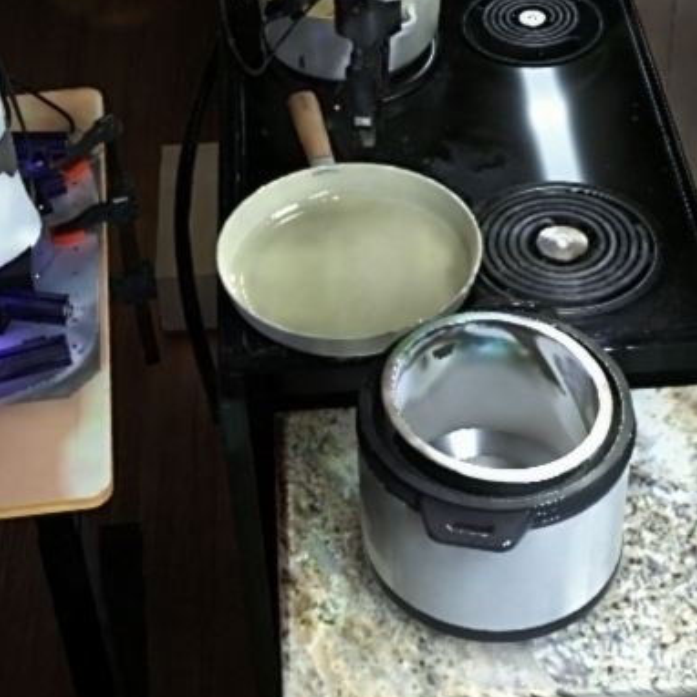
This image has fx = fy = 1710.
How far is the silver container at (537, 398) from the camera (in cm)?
153.1
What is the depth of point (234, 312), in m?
1.88
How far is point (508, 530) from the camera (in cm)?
145.4
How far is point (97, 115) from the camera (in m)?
2.14
